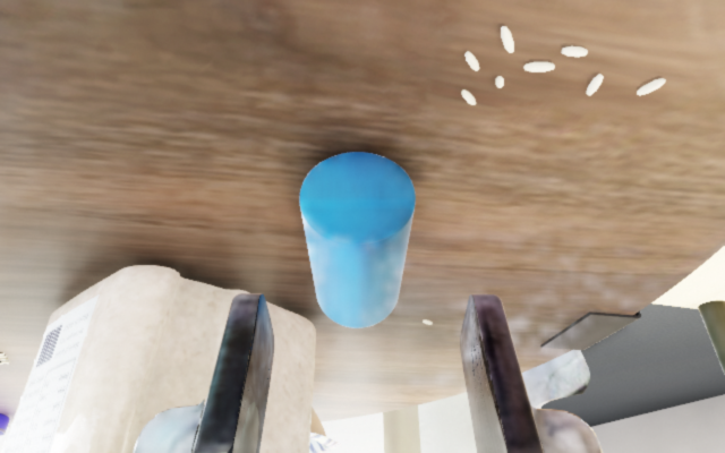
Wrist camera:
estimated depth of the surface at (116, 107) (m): 0.118
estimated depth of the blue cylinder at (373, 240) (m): 0.115
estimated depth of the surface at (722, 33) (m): 0.100
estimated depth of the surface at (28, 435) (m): 0.176
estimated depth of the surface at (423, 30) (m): 0.099
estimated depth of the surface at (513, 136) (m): 0.127
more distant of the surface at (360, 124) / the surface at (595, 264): surface at (595, 264)
